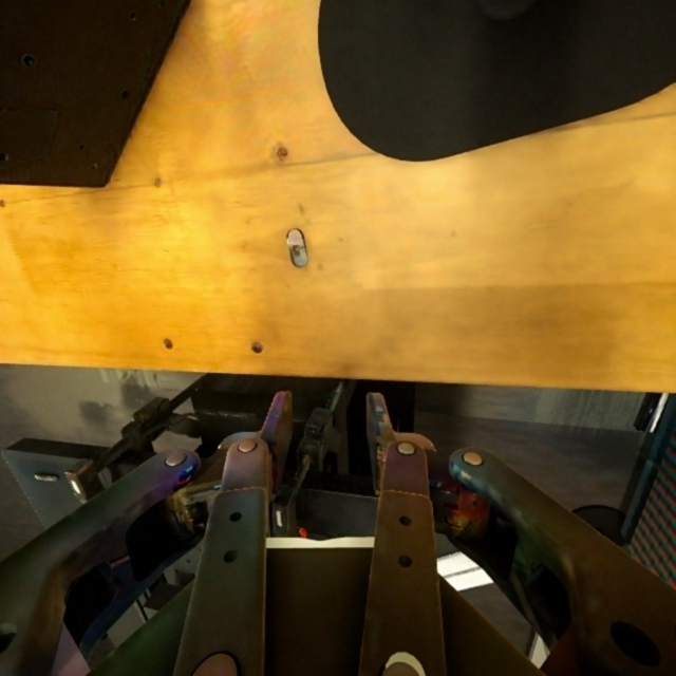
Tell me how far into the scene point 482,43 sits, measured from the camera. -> 15.0 cm
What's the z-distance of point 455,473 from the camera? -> 9.0 cm
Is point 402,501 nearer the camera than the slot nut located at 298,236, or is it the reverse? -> point 402,501
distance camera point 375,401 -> 13.1 cm
